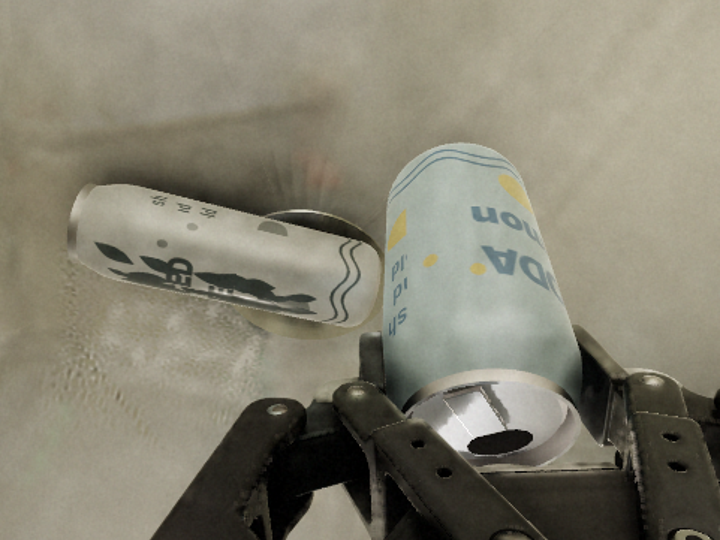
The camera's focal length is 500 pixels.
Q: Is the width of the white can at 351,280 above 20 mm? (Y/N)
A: Y
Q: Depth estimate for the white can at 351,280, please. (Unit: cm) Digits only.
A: 26.7
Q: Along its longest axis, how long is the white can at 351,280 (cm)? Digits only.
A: 15.5
